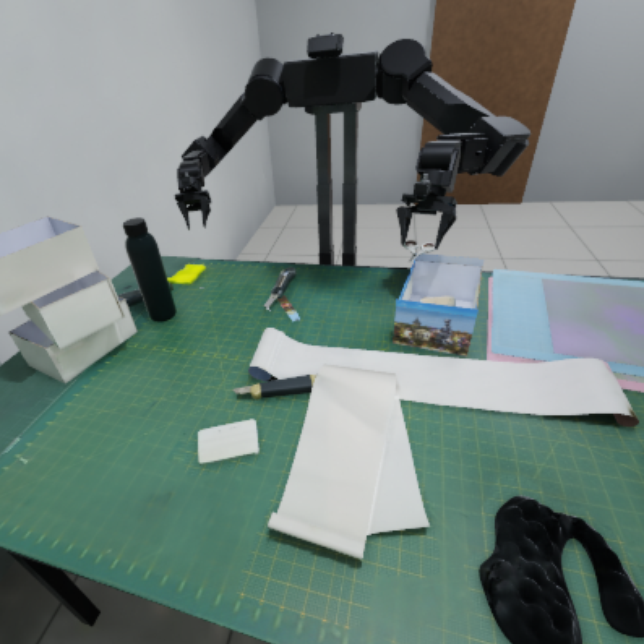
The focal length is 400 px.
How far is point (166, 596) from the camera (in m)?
0.493
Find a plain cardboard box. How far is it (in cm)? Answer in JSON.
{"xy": [2, 274], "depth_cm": 69.9}
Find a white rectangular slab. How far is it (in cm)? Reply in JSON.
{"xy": [214, 438], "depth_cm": 67.6}
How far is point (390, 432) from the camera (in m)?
0.655
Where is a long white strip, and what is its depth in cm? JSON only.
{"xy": [591, 393], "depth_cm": 64.6}
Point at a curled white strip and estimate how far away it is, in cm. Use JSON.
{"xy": [331, 446], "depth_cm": 64.0}
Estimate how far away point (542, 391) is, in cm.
68.2
